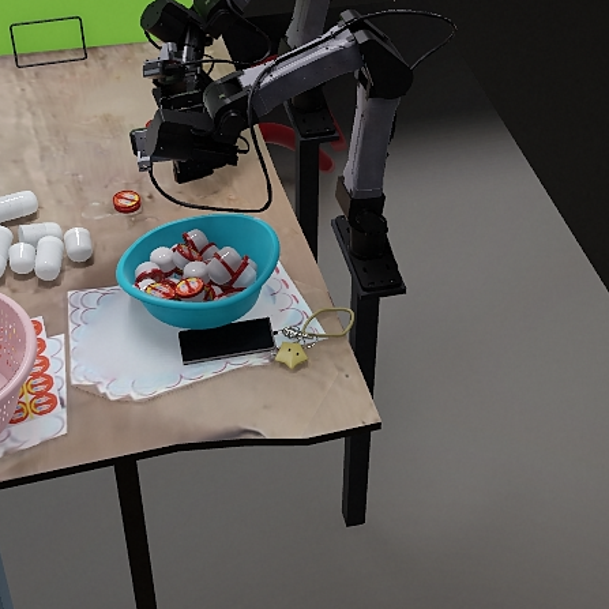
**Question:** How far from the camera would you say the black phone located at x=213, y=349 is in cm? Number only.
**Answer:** 193

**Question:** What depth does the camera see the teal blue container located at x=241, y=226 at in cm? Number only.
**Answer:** 207

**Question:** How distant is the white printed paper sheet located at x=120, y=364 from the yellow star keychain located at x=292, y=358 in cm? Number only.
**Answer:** 27

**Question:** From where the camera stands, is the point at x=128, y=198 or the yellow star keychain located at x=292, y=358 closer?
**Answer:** yellow star keychain located at x=292, y=358

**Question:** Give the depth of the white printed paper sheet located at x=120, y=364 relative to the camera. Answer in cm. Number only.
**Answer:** 192

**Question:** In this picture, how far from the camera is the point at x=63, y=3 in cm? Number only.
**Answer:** 254

